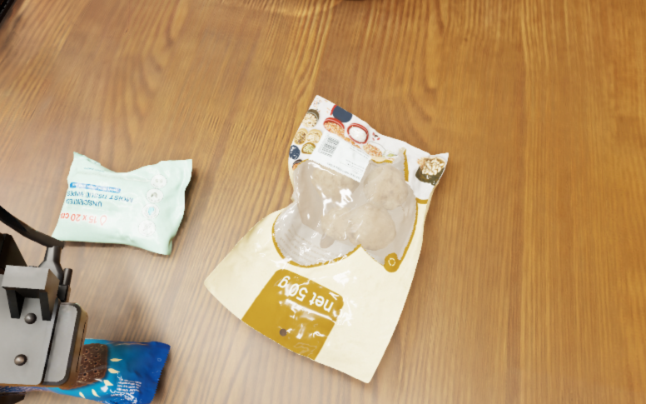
Input: how far away is the light teal packet at pixel (130, 207) from the camera in this shot
Roughly is fine.
Output: 17 inches.
Input: What is the depth value of the beige dried food bag at pixel (346, 296)? Roughly is fine.
Output: 15 inches.
Input: depth check: the point at (96, 355) vs the point at (1, 382), which is farther
Output: The point at (96, 355).
